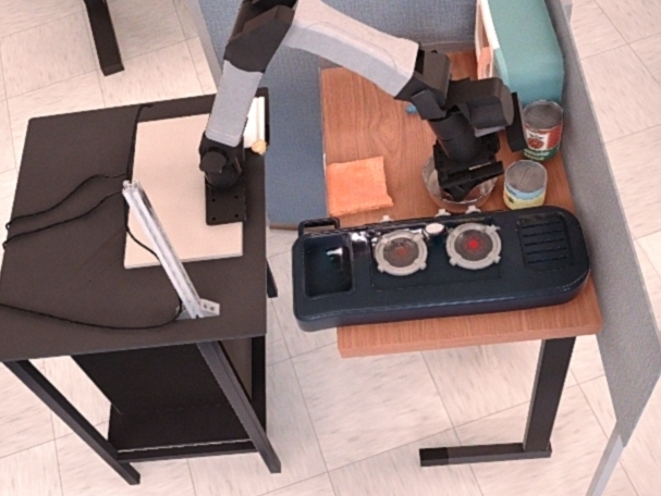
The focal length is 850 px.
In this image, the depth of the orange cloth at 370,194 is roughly 145 centimetres.
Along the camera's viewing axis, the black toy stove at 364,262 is 133 centimetres out.
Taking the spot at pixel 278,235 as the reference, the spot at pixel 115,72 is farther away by 42 centimetres.
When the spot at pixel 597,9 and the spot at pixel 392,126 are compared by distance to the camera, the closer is the spot at pixel 392,126.
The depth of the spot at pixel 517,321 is 130 centimetres.
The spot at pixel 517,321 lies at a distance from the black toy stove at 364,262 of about 25 centimetres.
